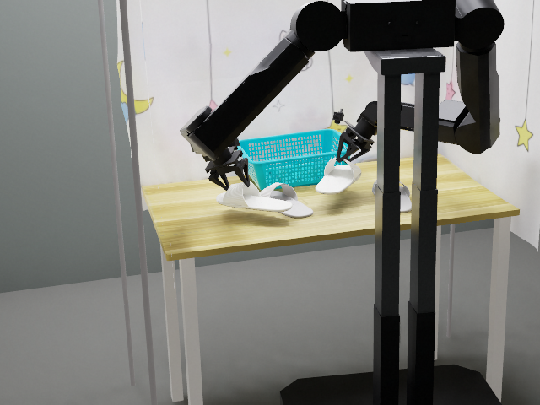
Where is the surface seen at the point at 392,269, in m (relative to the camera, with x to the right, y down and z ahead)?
(0.309, 0.169, 2.454)

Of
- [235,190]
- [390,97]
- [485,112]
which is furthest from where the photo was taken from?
[235,190]

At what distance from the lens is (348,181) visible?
283.7 centimetres

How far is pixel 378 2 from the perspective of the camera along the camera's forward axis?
7.629 feet

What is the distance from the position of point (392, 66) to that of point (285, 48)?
0.262 meters

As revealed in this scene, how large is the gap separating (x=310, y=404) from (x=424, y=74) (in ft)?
3.351

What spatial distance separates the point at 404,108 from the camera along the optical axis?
2.775 meters

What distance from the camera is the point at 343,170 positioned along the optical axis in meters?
2.919

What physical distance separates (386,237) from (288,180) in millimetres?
639

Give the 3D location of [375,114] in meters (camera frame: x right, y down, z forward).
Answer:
(0.303, -0.254, 2.809)

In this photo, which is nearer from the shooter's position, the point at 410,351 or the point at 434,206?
the point at 434,206

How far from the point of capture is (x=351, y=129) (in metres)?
2.826

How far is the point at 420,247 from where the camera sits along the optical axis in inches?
96.22

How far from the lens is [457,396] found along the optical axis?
277.9 cm

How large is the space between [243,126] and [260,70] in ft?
0.460

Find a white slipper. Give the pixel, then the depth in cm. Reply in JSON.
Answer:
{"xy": [337, 175], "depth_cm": 288.5}

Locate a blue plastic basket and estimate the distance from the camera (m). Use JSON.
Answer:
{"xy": [294, 174], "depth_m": 2.991}

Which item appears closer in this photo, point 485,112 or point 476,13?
point 476,13

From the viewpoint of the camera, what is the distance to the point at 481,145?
265.0cm
